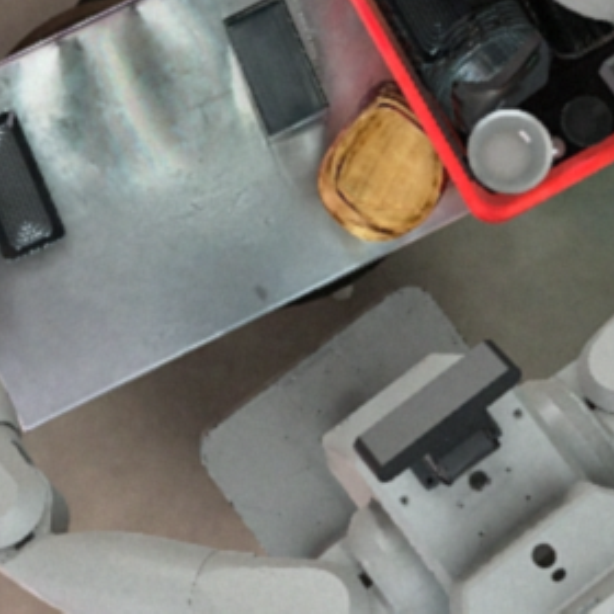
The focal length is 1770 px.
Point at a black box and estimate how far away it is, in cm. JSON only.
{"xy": [281, 77], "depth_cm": 257.3}
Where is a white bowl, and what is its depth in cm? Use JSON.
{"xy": [525, 154], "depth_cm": 251.0}
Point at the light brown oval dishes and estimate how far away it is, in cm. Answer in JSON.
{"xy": [408, 158], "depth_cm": 260.7}
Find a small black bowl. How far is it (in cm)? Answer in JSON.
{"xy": [588, 112], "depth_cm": 251.7}
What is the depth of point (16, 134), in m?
2.64
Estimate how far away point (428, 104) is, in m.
2.54
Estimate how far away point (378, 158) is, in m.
2.61
